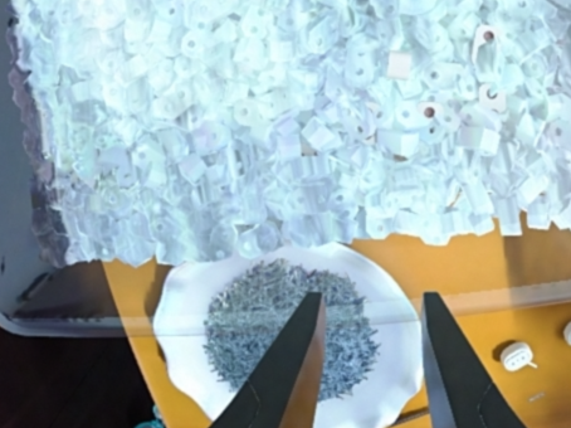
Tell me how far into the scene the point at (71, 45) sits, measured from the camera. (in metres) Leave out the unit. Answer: 0.186
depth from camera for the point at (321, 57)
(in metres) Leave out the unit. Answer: 0.183
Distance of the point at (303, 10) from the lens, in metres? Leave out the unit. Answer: 0.171
